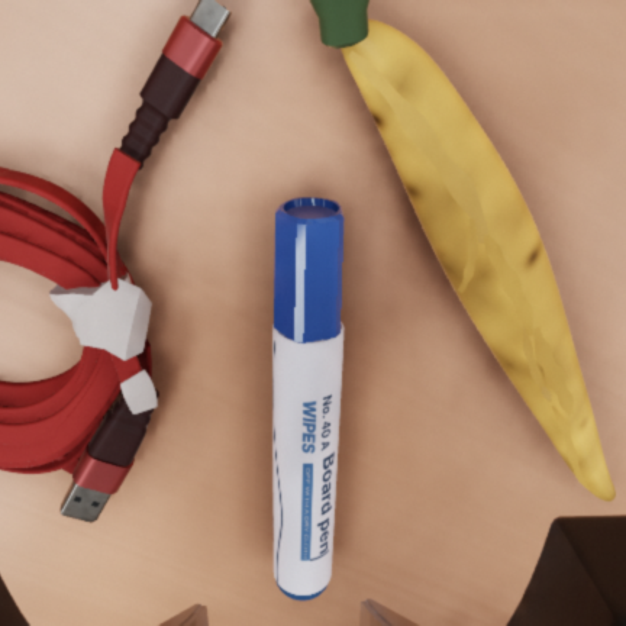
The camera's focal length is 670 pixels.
Distance from the claw tips to the board pen at pixel (302, 538) is estimated at 1.6in.
Relative to the gripper's fingertips, the surface at (306, 422) is positioned 0.2in right, 1.1in up and 1.4in forward.
To line the gripper up with the surface at (397, 354), it needs to move 1.3in right.
The TCP must translate sideways to align with the surface at (432, 196), by 1.3in right.
Along the camera's viewing axis, the surface at (432, 196) is 5.7in out.
In the gripper's frame, the surface at (397, 354) sits relative to its pointing line, up or down, at 1.5in up.
